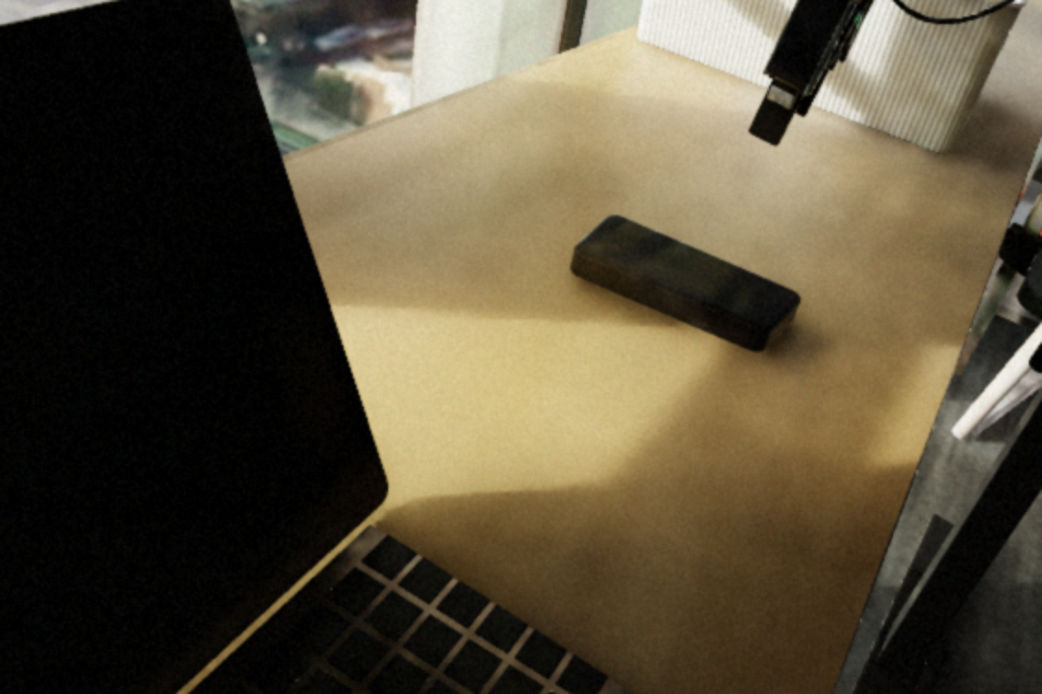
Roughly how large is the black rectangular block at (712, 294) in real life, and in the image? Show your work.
Actual span: about 13.9 cm
Endpoints: (582, 239), (786, 326)
Span in the image = sqrt((786 - 582)^2 + (326 - 239)^2) = 222 px
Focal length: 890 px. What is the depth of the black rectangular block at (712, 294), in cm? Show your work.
Depth = focal length * actual span / span in the image = 890 * 13.9 / 222 = 55.7 cm
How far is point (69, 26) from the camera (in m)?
0.27
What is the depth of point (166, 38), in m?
0.30
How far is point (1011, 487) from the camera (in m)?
1.03
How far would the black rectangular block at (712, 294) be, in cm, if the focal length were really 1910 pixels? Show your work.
Depth = focal length * actual span / span in the image = 1910 * 13.9 / 222 = 119.6 cm
